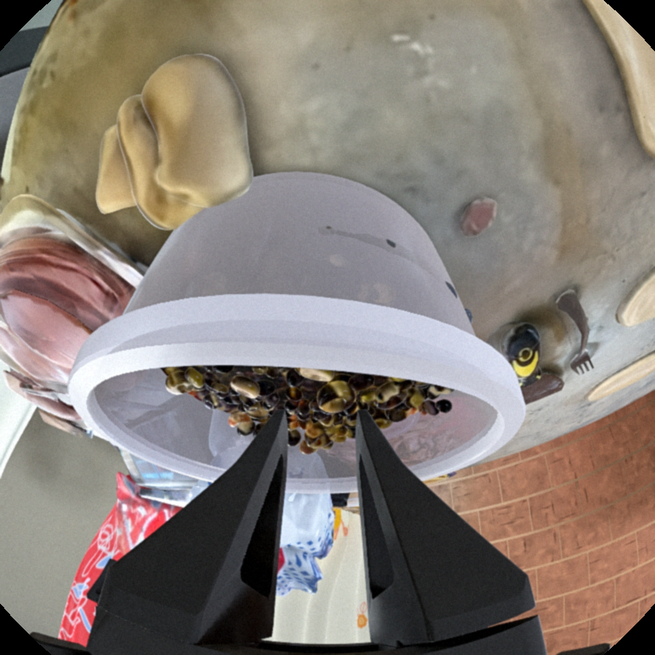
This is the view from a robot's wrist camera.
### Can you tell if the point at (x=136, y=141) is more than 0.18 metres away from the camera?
No.

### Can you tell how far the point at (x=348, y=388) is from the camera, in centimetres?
12.8 centimetres, roughly.

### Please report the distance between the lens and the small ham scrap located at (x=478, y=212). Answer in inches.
The small ham scrap located at (x=478, y=212) sits about 5.1 inches away.

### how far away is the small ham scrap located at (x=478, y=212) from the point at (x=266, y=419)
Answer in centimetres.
My estimate is 18.9 centimetres.

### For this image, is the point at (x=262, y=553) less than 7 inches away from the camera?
Yes.

